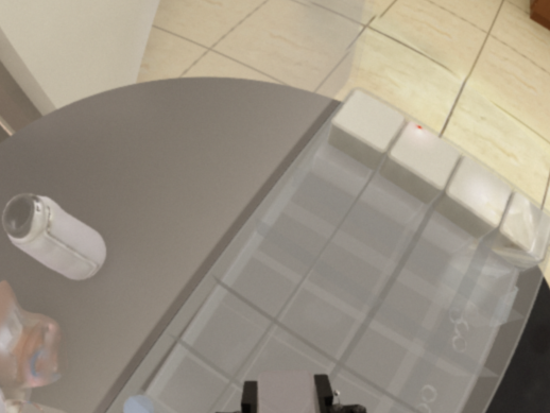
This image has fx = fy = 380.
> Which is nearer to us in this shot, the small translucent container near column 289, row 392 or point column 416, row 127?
That would be the small translucent container near column 289, row 392.
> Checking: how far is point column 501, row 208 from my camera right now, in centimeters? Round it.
Maybe 27 cm.
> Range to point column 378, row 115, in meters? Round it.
0.30 m from the camera.
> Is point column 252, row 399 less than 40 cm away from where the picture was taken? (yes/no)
Yes
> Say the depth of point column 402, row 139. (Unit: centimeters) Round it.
About 29 cm from the camera.
